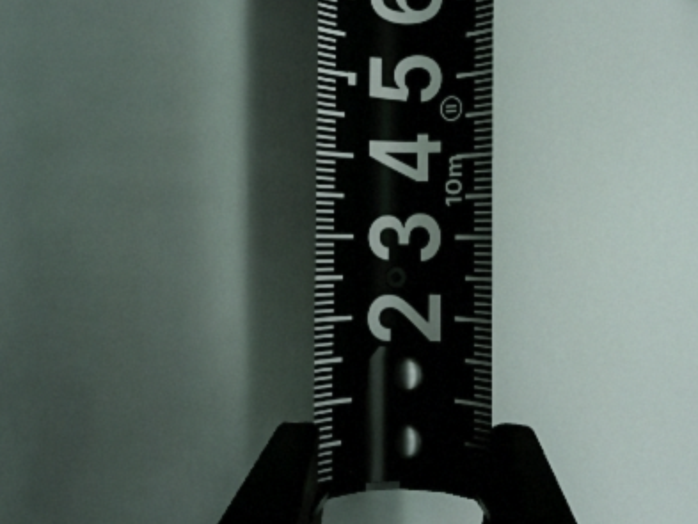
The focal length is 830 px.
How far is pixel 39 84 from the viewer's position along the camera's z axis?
157 mm

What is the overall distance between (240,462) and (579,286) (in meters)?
0.069

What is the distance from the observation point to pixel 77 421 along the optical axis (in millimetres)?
156

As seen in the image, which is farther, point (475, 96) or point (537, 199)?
point (537, 199)

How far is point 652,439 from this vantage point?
5.84 inches

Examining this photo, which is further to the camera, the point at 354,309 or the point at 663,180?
the point at 663,180

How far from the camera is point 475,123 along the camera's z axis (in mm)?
100

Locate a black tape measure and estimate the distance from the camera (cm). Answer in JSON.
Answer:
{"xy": [425, 166], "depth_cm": 10.3}

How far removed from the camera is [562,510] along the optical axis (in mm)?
84

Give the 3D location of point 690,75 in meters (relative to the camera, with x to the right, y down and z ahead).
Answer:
(0.063, -0.034, 0.148)

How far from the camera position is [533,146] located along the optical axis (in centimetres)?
15.0

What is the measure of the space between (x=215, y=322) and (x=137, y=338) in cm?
1.5

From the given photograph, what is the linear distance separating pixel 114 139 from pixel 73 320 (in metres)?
0.034

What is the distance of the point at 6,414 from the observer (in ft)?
0.516

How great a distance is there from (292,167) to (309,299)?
0.024 metres

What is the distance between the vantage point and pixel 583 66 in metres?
0.149

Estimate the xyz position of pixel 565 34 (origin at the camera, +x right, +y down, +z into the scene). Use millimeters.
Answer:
(40, -42, 150)
